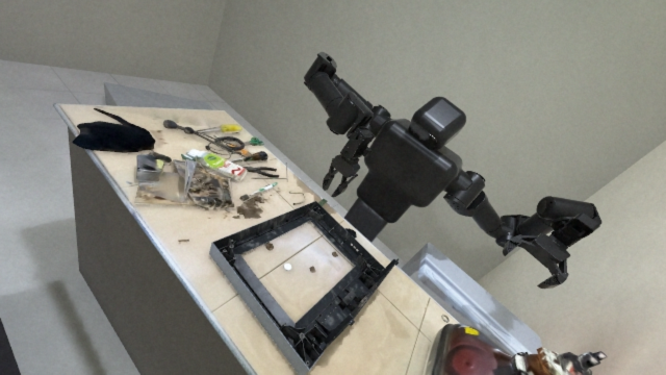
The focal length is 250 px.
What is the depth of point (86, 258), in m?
1.002
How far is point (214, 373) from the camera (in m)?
0.592
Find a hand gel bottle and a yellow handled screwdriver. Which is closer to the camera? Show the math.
Hand gel bottle: at (206, 157), depth ≈ 79.3 cm
Yellow handled screwdriver: at (227, 128), depth ≈ 100.5 cm
Comparison: 79.3 < 100.5
Closer: hand gel bottle
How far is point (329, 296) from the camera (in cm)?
65.0
